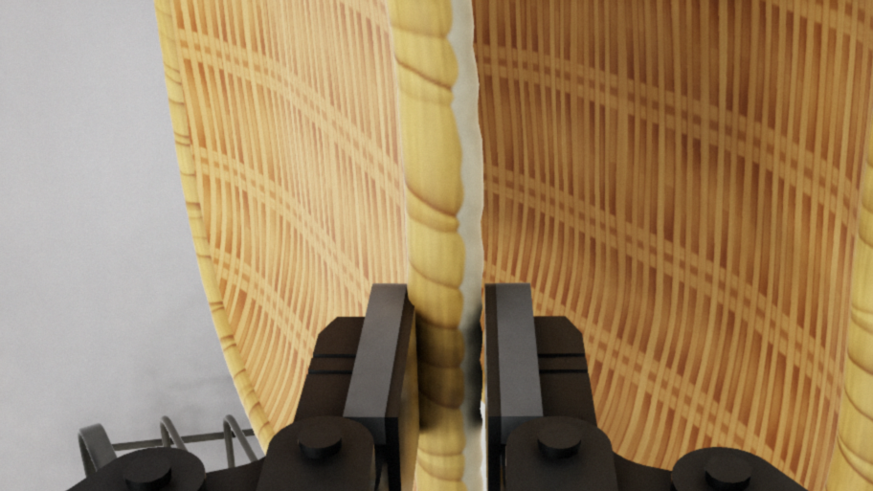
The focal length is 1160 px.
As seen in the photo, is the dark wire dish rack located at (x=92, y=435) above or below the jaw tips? Below
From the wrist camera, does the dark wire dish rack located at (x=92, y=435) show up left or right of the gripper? Left
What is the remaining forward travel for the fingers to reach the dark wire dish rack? 282 mm
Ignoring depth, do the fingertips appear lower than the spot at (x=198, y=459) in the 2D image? No
